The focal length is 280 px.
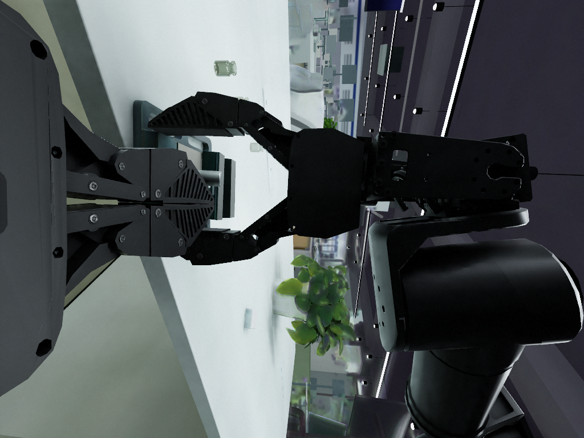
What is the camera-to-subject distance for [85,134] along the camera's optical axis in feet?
0.315

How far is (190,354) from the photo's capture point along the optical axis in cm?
37.8

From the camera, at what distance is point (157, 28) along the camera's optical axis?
27.0 centimetres

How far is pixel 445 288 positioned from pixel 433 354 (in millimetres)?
85

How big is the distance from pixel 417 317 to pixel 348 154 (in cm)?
12.1

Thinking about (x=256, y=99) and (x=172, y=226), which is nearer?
(x=172, y=226)

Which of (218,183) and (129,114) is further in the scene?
(129,114)

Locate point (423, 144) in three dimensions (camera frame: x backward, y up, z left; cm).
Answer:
(-17.5, 4.7, -8.3)

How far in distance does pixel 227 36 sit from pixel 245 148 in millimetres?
202

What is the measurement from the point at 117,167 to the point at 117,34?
7.24 inches

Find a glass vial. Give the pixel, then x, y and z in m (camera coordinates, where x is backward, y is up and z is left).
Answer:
[223,65], at (-0.406, 0.225, 0.101)

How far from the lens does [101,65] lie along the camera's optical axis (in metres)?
0.205

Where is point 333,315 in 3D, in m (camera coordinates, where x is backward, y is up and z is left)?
(-0.966, -0.335, -0.146)

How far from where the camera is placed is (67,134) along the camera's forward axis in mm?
93

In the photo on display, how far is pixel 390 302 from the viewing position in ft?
0.624

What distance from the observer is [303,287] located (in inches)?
39.93

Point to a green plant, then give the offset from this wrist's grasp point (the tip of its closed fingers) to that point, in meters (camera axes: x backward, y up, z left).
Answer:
(320, 302), offset (-0.756, -0.301, -0.168)

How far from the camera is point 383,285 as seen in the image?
7.79 inches

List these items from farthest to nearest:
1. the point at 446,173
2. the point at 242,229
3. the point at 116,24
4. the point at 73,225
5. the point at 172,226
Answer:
the point at 242,229 → the point at 116,24 → the point at 446,173 → the point at 172,226 → the point at 73,225
